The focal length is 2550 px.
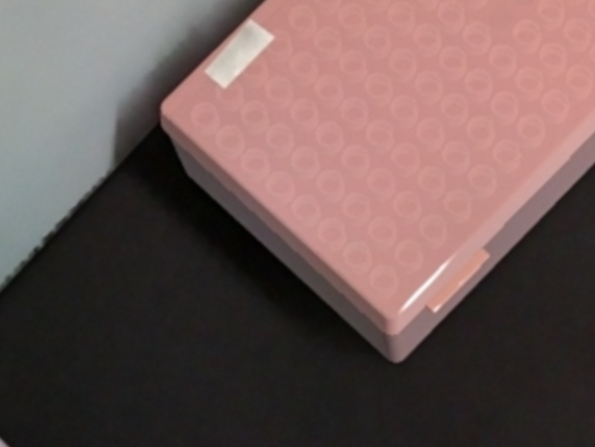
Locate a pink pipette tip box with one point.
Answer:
(477,77)

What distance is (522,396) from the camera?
0.679 m

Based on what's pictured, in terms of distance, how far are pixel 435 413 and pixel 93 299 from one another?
9.8cm

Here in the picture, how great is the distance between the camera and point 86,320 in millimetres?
692

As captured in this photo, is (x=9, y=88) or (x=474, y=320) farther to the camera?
(x=474, y=320)

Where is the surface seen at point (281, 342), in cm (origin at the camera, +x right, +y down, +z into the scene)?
(-0.4, 3.2, 68.7)

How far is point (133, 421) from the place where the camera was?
68.4 centimetres

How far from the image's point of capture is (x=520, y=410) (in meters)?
0.678

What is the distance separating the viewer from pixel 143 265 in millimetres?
695

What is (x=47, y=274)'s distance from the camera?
2.285ft

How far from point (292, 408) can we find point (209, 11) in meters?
0.109

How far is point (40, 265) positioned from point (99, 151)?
0.118ft

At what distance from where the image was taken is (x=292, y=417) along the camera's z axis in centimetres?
68.1

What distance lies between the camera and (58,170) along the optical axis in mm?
674

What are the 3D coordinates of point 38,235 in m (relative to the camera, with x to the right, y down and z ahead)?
(-0.071, 0.003, 0.699)

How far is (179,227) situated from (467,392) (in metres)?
0.091

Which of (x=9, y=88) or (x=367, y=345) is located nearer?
(x=9, y=88)
